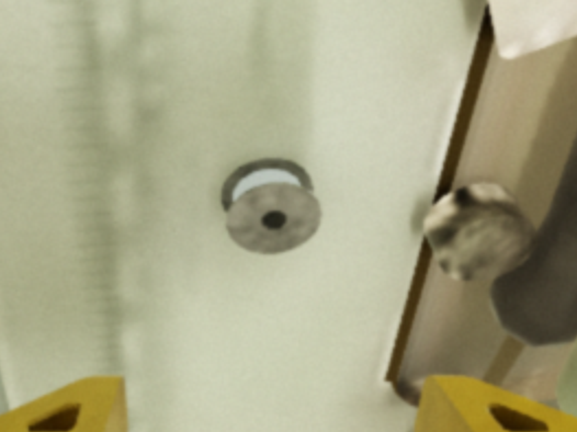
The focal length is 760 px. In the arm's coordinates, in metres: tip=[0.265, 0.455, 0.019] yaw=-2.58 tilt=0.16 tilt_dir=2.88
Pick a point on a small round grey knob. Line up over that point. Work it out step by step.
Small round grey knob: at (490, 222)
Spot straight below the gripper: (207, 92)
Offset right in the image ≈ 0.063 m
Offset up in the image ≈ -0.030 m
Image right, in the arm's axes = (cos(yaw), sin(yaw)) = (cos(-2.58), sin(-2.58)) = (-0.846, -0.533)
Image up, in the arm's axes = (-sin(yaw), cos(yaw)) = (0.533, -0.846)
Move = offset right × image right + offset up × image up = 0.063 × (-0.846, -0.533) + (-0.030) × (0.533, -0.846) = (-0.069, -0.008) m
New position = tip + move = (0.265, 0.455) + (-0.069, -0.008) = (0.196, 0.447) m
Length of the move = √((-0.069)² + (-0.008)²) = 0.069 m
Lined up already (within 0.02 m)? 0.069 ≥ 0.02, so no
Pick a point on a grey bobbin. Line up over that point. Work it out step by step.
Grey bobbin: at (255, 220)
Spot straight below the gripper: (207, 92)
Offset right in the image ≈ 0.010 m
Offset up in the image ≈ -0.029 m
Image right, in the arm's axes = (cos(yaw), sin(yaw)) = (cos(-2.58), sin(-2.58)) = (-0.846, -0.533)
Image up, in the arm's axes = (-sin(yaw), cos(yaw)) = (0.533, -0.846)
Move = offset right × image right + offset up × image up = 0.010 × (-0.846, -0.533) + (-0.029) × (0.533, -0.846) = (-0.024, 0.019) m
New position = tip + move = (0.265, 0.455) + (-0.024, 0.019) = (0.241, 0.474) m
Length of the move = √((-0.024)² + 0.019²) = 0.031 m
Lined up already (within 0.02 m)? 0.031 ≥ 0.02, so no
